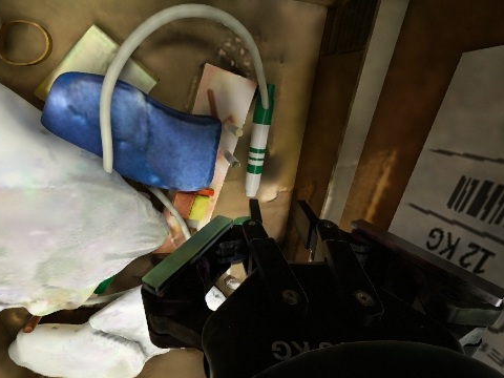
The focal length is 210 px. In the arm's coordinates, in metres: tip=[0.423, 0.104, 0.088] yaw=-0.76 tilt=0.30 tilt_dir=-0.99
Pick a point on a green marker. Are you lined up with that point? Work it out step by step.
Green marker: at (258, 128)
Going straight down, the gripper lands at: (248, 178)
Error right in the image ≈ 0.007 m
Error up in the image ≈ 0.055 m
Image right, in the arm's axes = (cos(yaw), sin(yaw)) = (cos(-0.76), sin(-0.76)) = (0.725, -0.689)
Image up, in the arm's axes = (-sin(yaw), cos(yaw)) = (0.689, 0.725)
Move = error right · image right + error up · image up = 0.007 · (0.725, -0.689) + 0.055 · (0.689, 0.725) = (0.043, 0.035) m
Goal = tip + move = (0.423, 0.104) + (0.043, 0.035) = (0.466, 0.139) m
Distance to move = √(0.043² + 0.035²) = 0.055 m
Lined up (within 0.02 m)? 0.055 ≥ 0.02, so no
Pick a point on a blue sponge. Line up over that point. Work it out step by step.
Blue sponge: at (145, 150)
Going straight down, the gripper lands at: (248, 178)
Error right in the image ≈ -0.099 m
Error up in the image ≈ 0.044 m
Image right, in the arm's axes = (cos(yaw), sin(yaw)) = (cos(-0.76), sin(-0.76)) = (0.725, -0.689)
Image up, in the arm's axes = (-sin(yaw), cos(yaw)) = (0.689, 0.725)
Move = error right · image right + error up · image up = -0.099 · (0.725, -0.689) + 0.044 · (0.689, 0.725) = (-0.041, 0.100) m
Goal = tip + move = (0.423, 0.104) + (-0.041, 0.100) = (0.382, 0.204) m
Distance to move = √((-0.041)² + 0.100²) = 0.108 m
Lined up before moving (within 0.02 m)? 0.108 ≥ 0.02, so no
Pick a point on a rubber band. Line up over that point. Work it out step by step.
Rubber band: at (1, 47)
Going straight down, the gripper lands at: (248, 178)
Error right in the image ≈ -0.188 m
Error up in the image ≈ 0.112 m
Image right, in the arm's axes = (cos(yaw), sin(yaw)) = (cos(-0.76), sin(-0.76)) = (0.725, -0.689)
Image up, in the arm's axes = (-sin(yaw), cos(yaw)) = (0.689, 0.725)
Move = error right · image right + error up · image up = -0.188 · (0.725, -0.689) + 0.112 · (0.689, 0.725) = (-0.059, 0.211) m
Goal = tip + move = (0.423, 0.104) + (-0.059, 0.211) = (0.364, 0.315) m
Distance to move = √((-0.059)² + 0.211²) = 0.219 m
Lined up before moving (within 0.02 m)? 0.219 ≥ 0.02, so no
